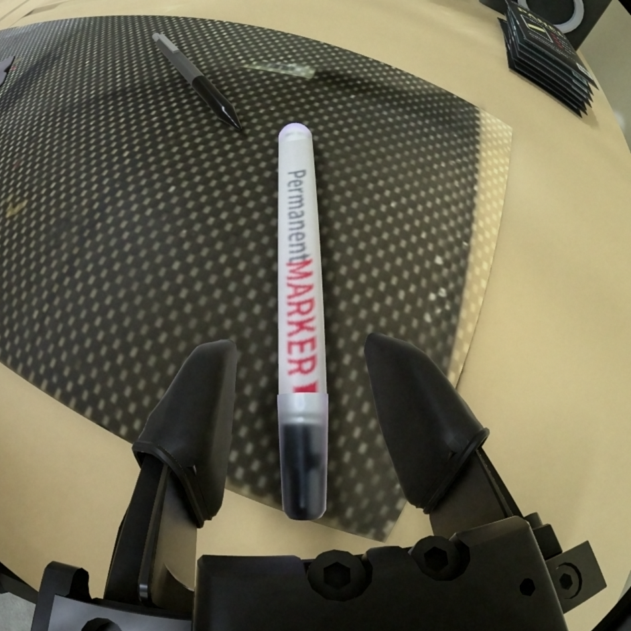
<question>how much distance between gripper fingers and the black packet at <525, 35>
Write numbers in words.</question>
<answer>Three hundred forty-four millimetres</answer>
<question>The gripper needs to line up with the spot at <483, 184>; what side-to-side move does that take? Write numbers in words.</question>
<answer>Right by one hundred three millimetres</answer>
<question>if the hand moves 21 millimetres straight ahead, does it still fall short of the spot at <214, 237></question>
<answer>Yep</answer>
<question>What's the distance from the claw tips to the spot at <324, 264>? Write numbers in words.</question>
<answer>Thirty-nine millimetres</answer>
<question>I need to line up with the spot at <214, 237>. How far sideways? Write numbers in words.</question>
<answer>Left by thirty-one millimetres</answer>
